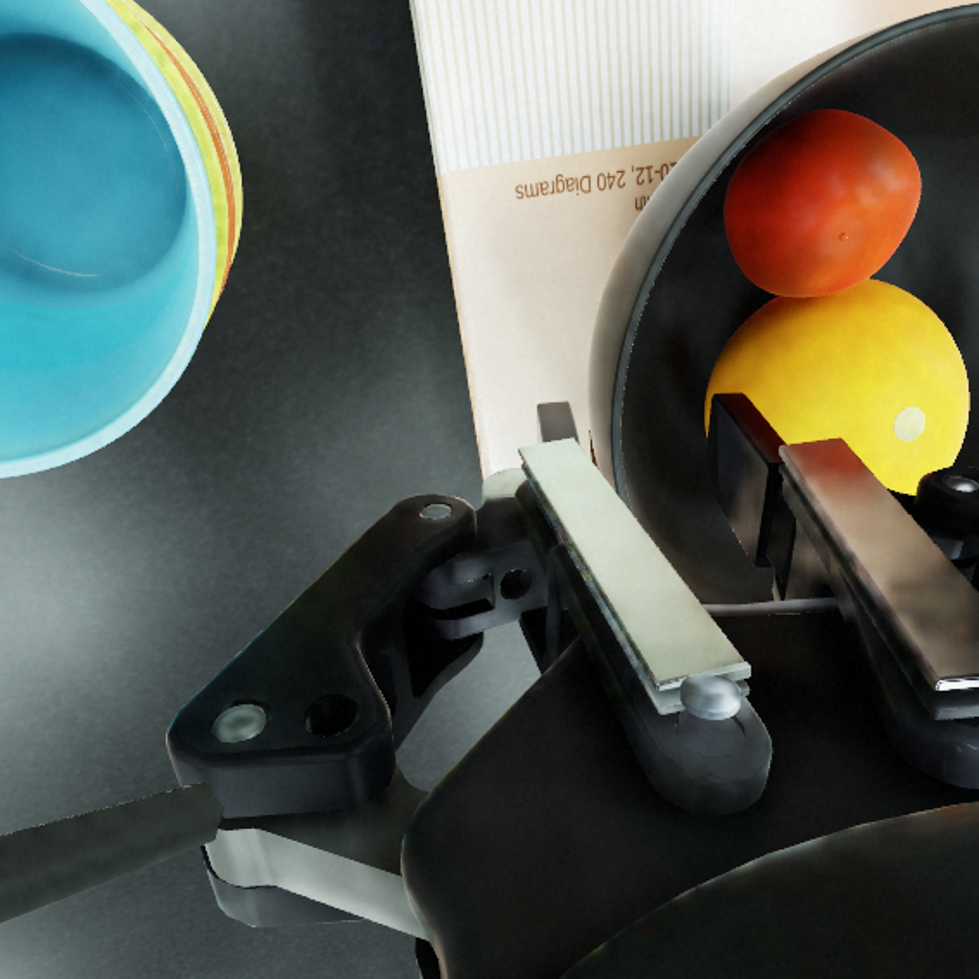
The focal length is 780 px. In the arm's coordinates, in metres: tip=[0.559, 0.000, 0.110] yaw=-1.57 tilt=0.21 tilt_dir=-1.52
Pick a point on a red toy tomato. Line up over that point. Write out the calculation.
Red toy tomato: pixel (860, 206)
Going straight down, the gripper lands at: (616, 420)
Offset right in the picture ≈ 0.066 m
Offset up in the picture ≈ 0.041 m
Picture right, in the arm's axes = (cos(yaw), sin(yaw)) = (cos(-1.57), sin(-1.57)) = (0.001, -1.000)
Picture up, in the arm's axes = (-sin(yaw), cos(yaw)) = (1.000, 0.001)
Move = offset right × picture right + offset up × picture up = 0.066 × (0.001, -1.000) + 0.041 × (1.000, 0.001) = (0.041, -0.066) m
Goal = tip + move = (0.559, 0.000) + (0.041, -0.066) = (0.600, -0.066) m
Distance to move = √(0.041² + (-0.066)²) = 0.078 m
Already lined up (within 0.02 m)? 0.078 ≥ 0.02, so no
